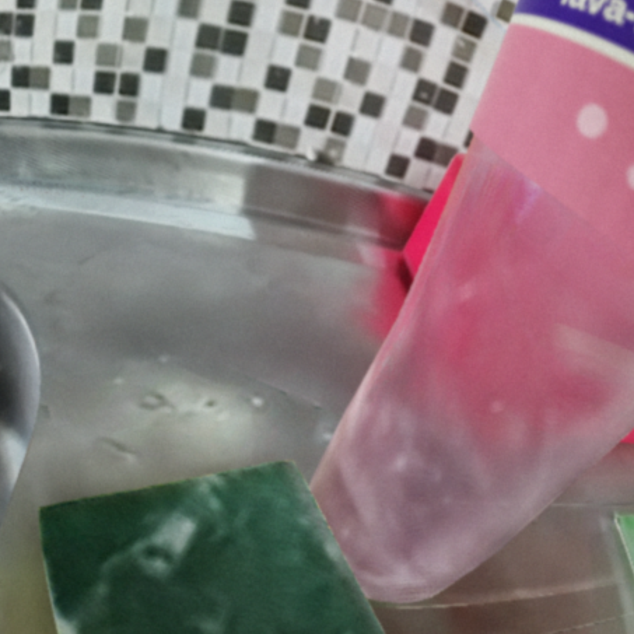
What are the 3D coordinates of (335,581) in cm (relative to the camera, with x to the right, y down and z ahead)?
(0.6, 6.6, 10.4)

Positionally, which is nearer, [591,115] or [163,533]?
[591,115]

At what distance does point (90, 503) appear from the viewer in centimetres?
10.0

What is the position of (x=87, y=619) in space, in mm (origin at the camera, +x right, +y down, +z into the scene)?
(-50, 66, 77)

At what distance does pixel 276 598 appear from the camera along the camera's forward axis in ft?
0.32

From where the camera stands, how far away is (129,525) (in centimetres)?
9.9

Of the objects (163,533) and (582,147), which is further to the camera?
(163,533)

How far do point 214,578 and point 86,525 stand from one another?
0.03 meters

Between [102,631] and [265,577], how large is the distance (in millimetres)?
41

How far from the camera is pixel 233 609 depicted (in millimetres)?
91

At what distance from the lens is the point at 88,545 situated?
9.1 centimetres

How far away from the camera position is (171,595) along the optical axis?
8.9 centimetres

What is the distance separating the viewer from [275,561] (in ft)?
0.34

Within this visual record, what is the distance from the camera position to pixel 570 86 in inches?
2.03

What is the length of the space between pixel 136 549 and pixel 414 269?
0.763 ft

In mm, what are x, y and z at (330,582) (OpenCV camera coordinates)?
(5, 66, 103)

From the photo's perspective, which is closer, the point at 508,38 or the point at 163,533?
the point at 508,38

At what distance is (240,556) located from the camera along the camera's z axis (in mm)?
102

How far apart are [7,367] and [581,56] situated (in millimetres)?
270

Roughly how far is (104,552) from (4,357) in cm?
17.3

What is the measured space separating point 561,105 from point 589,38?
0.01 m
